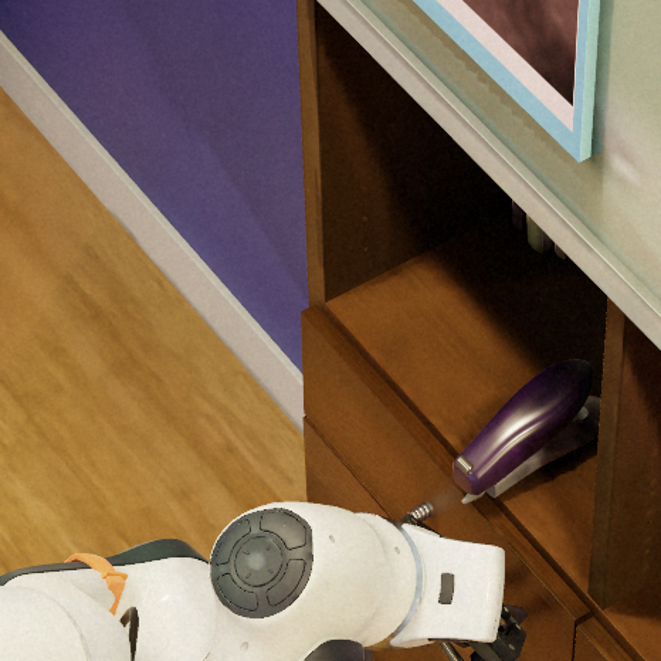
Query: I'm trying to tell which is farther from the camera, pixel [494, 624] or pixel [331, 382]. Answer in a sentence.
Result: Comparing pixel [494, 624] with pixel [331, 382], the object at greater depth is pixel [331, 382].
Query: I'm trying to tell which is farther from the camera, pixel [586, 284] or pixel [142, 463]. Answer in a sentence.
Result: Comparing pixel [586, 284] with pixel [142, 463], the object at greater depth is pixel [142, 463].
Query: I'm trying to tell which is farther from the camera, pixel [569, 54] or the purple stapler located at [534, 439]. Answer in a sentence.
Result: Comparing pixel [569, 54] with the purple stapler located at [534, 439], the object at greater depth is the purple stapler located at [534, 439].
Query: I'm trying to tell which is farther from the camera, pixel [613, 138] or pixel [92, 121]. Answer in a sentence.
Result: Comparing pixel [613, 138] with pixel [92, 121], the object at greater depth is pixel [92, 121].
